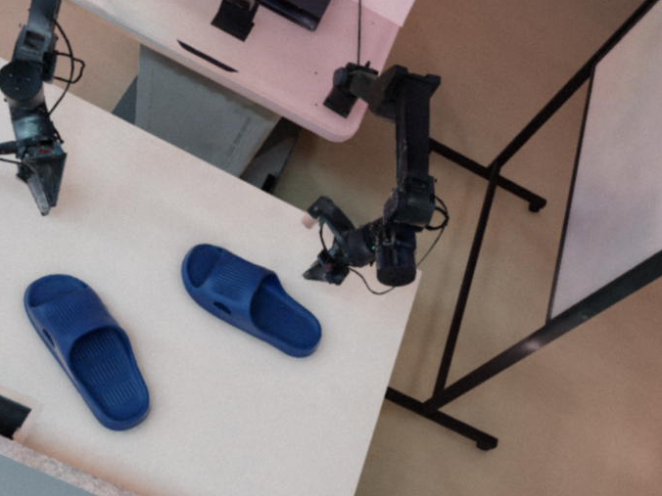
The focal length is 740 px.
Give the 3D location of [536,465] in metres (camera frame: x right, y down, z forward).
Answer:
(0.627, 0.664, 2.256)

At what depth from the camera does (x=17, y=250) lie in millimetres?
1232

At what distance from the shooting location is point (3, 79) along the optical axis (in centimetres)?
109.7

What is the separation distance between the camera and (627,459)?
238.5 cm

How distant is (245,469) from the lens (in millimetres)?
1195

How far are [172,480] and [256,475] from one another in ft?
0.438

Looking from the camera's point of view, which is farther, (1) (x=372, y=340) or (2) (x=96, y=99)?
(2) (x=96, y=99)

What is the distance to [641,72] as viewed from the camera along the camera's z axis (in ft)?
5.989

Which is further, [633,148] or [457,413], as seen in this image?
[457,413]

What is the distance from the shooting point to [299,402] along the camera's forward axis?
128.1 cm

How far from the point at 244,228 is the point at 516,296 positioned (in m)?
1.401

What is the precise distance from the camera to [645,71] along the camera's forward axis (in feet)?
5.927

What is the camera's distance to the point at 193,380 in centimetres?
123.4

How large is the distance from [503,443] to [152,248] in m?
1.391

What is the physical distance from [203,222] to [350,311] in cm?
32.1

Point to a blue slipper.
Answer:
(65, 302)

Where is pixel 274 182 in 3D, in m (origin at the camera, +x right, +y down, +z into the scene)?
(-0.169, -0.196, 2.238)

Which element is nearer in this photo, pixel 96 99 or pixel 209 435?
pixel 209 435
